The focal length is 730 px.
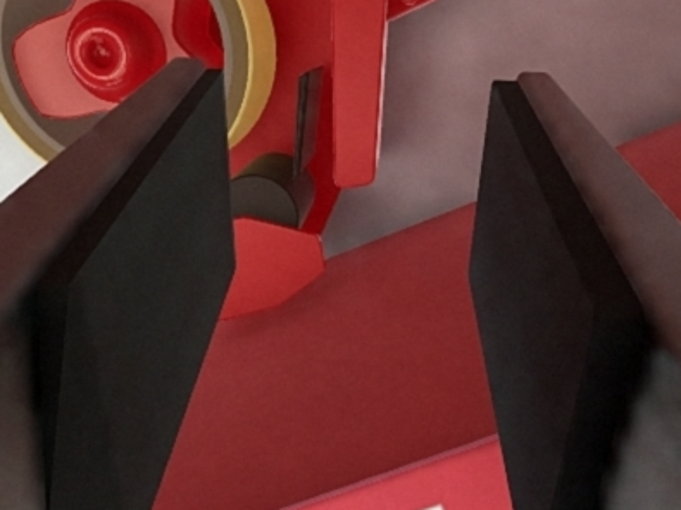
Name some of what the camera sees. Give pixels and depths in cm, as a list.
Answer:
- red tape dispenser (266,12): 26.0 cm

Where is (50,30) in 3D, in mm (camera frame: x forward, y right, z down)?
(237, -92, -72)

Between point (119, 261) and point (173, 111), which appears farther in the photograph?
point (173, 111)

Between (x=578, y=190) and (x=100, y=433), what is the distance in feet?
0.137

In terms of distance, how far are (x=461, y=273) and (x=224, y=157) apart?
0.135 m

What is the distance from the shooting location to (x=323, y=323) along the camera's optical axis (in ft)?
0.740

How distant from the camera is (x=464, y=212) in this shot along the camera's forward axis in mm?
277

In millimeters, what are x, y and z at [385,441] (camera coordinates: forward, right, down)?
(143, 9, 37)

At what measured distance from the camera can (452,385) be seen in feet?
0.502

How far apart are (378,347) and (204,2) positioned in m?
0.148

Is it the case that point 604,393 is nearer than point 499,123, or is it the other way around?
point 604,393

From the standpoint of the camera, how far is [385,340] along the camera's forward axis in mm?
192

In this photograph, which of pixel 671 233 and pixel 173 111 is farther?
pixel 173 111

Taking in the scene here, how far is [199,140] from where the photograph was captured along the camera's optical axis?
78 millimetres

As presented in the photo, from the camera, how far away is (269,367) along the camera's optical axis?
20.8cm

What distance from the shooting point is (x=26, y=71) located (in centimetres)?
24.1

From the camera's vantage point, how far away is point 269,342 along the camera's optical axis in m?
0.230

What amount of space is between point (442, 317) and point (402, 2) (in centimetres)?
10.7
